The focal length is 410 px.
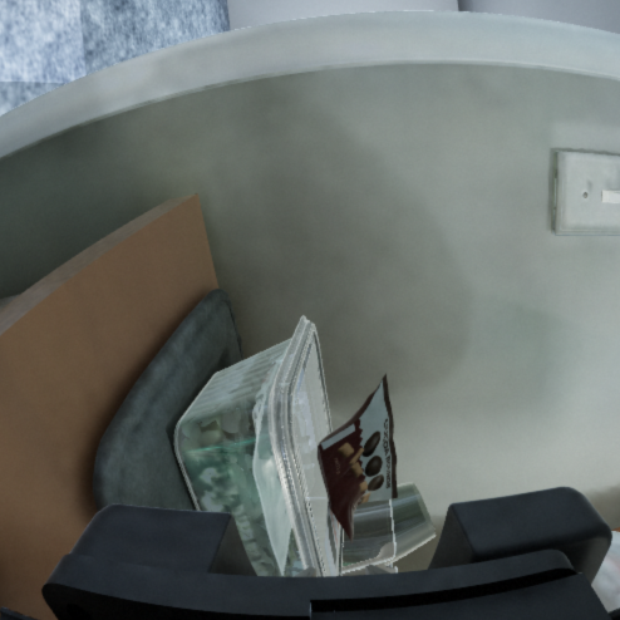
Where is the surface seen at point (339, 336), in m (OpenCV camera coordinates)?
(0.027, 0.024, 0.369)

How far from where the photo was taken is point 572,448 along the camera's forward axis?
0.417 meters

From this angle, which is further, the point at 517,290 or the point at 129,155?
the point at 517,290

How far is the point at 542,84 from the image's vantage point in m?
0.256

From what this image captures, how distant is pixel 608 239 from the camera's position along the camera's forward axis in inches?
11.98

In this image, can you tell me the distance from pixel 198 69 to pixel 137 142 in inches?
3.25

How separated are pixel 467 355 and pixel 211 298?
0.791 ft

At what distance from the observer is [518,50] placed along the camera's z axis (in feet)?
0.766

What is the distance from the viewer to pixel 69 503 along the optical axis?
0.383 feet

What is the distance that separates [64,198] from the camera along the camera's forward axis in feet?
1.068

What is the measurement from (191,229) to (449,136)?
0.205 meters

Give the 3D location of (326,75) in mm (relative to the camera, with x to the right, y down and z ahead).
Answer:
(11, -175, 273)

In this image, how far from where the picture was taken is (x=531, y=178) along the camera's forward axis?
292mm

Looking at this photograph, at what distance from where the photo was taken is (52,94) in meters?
0.268

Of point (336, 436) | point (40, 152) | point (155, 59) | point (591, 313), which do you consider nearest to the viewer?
point (336, 436)

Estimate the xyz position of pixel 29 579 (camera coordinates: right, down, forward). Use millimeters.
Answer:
(-88, 80, 86)

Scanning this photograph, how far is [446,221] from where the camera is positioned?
315mm

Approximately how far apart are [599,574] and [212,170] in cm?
38.0

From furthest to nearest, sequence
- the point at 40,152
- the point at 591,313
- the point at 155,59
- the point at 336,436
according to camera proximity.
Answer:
the point at 591,313 → the point at 40,152 → the point at 155,59 → the point at 336,436

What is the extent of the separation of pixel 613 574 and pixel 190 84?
415 millimetres

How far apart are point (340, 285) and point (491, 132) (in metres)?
0.179

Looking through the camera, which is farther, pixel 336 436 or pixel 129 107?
pixel 129 107

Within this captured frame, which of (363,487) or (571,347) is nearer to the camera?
(363,487)
